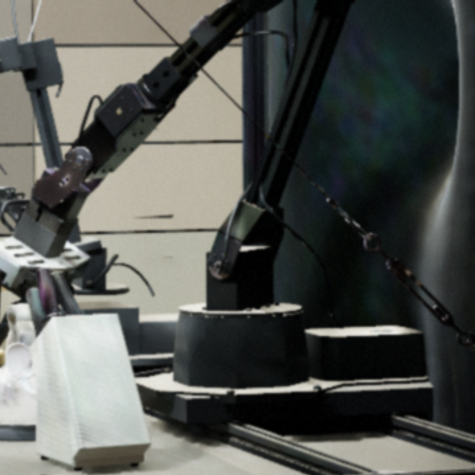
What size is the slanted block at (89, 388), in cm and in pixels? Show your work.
Real span ≈ 14.3 cm
Edge pixels: (85, 315), (95, 465)
Span in the image = √((95 − 85)² + (465 − 315)²) = 150 px
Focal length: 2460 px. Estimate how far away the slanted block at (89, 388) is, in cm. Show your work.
Distance from the camera = focal length × real span ÷ span in the image = 2460 × 14.3 ÷ 150 = 234.5 cm
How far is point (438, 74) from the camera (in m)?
2.550
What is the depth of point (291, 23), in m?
2.666
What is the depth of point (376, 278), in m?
2.562
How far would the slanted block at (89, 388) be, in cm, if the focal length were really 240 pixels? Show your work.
Distance from the camera = focal length × real span ÷ span in the image = 240 × 14.3 ÷ 150 = 22.9 cm
